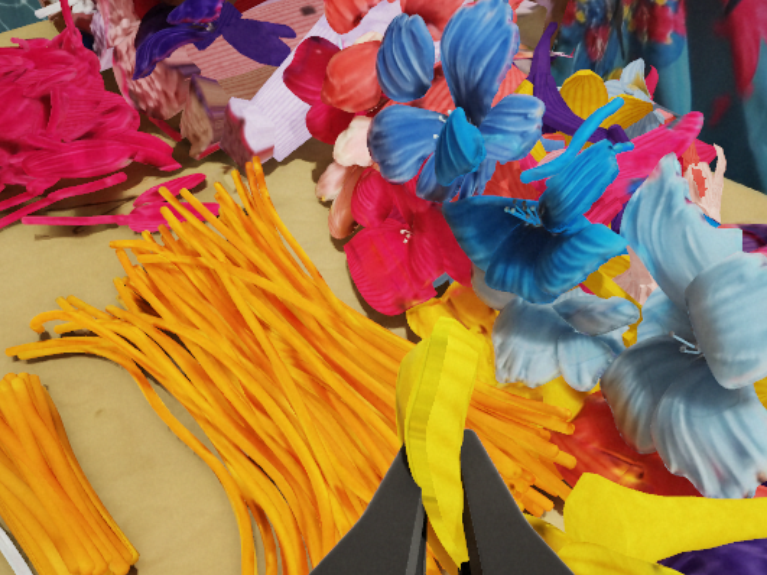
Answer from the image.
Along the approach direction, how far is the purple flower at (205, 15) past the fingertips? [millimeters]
312

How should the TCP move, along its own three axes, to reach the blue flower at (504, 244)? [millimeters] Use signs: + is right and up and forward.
33, -33, 178

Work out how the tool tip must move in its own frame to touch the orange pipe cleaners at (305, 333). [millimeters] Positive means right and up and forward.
-78, -94, 182

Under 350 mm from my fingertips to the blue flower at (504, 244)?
yes

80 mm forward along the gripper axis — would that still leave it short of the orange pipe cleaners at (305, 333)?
yes

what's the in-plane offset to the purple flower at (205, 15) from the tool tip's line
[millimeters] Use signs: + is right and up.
-157, 67

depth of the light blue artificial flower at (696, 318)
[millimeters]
200

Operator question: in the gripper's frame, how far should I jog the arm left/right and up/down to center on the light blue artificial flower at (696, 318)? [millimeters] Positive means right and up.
95, -24

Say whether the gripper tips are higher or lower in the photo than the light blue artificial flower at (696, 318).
lower

